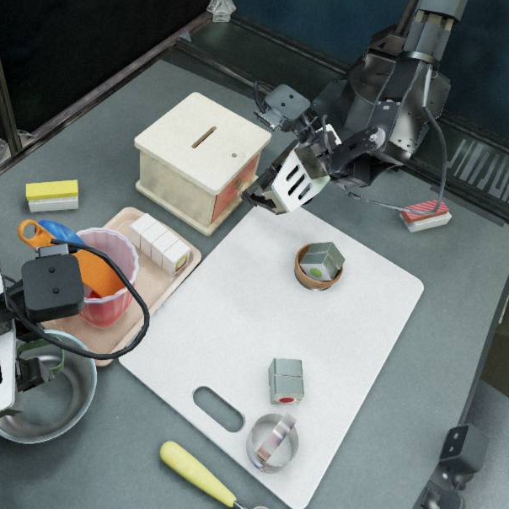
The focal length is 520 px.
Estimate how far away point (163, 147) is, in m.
0.75
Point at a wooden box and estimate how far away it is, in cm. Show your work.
Position in the image: (219, 152)
Opposite edges: (163, 207), (229, 109)
Size in pixels = √((229 - 163)² + (207 - 109)²) = 118 px
True size ≈ 18.4 cm
Depth = focal length × true size / size in pixels = 520 × 18.4 / 118 = 81.1 cm
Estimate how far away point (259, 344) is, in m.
0.68
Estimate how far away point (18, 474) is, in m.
0.56
